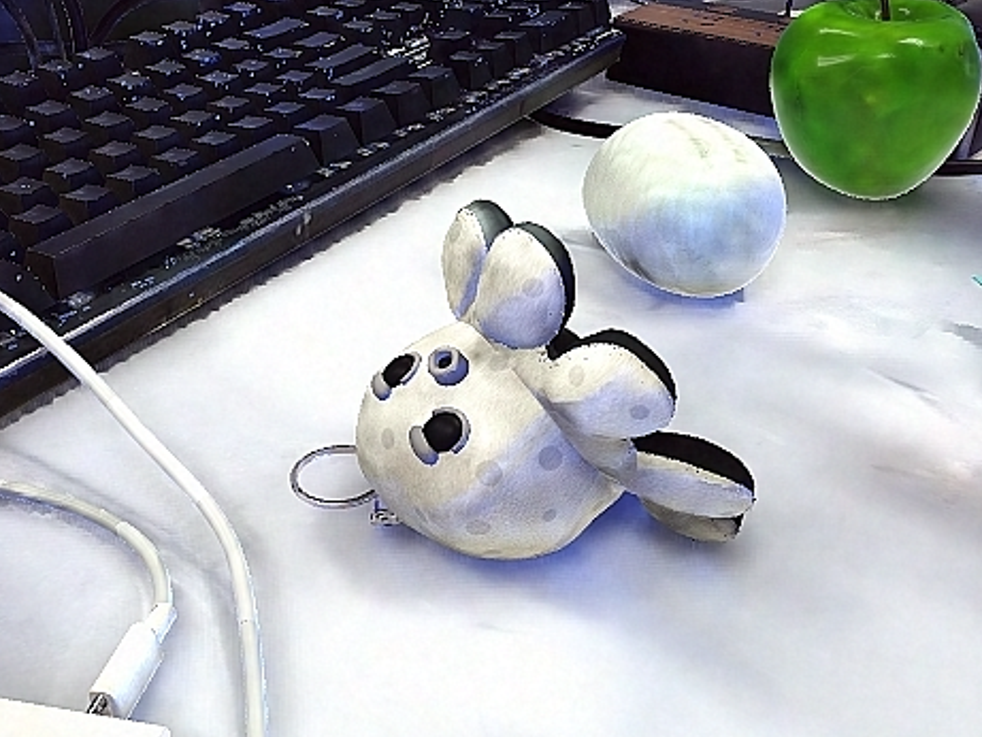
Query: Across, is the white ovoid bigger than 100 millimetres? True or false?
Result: false
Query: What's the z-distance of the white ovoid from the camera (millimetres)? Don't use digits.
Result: three hundred thirteen millimetres
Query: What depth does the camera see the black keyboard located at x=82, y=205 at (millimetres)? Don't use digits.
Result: three hundred eight millimetres
